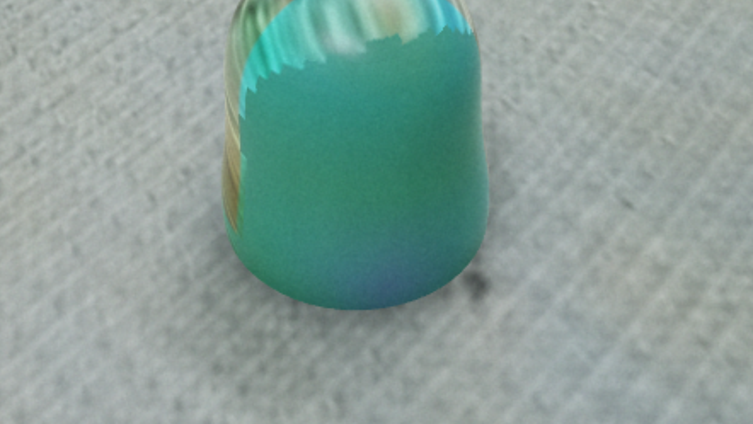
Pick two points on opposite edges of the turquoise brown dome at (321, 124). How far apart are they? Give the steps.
Physical size ≈ 5.4 cm
Edges: (224, 124), (483, 124)
Size in the image = 483 − 224 = 259 px
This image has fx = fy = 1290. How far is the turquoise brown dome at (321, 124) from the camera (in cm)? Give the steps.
Distance = focal length × physical size / size in the image = 1290 × 5.4 / 259 = 26.9 cm
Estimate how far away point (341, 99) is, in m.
0.246
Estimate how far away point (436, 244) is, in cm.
27.0
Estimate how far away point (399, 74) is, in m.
0.246
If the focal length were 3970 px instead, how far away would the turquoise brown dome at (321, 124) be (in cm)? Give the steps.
Distance = focal length × physical size / size in the image = 3970 × 5.4 / 259 = 82.8 cm
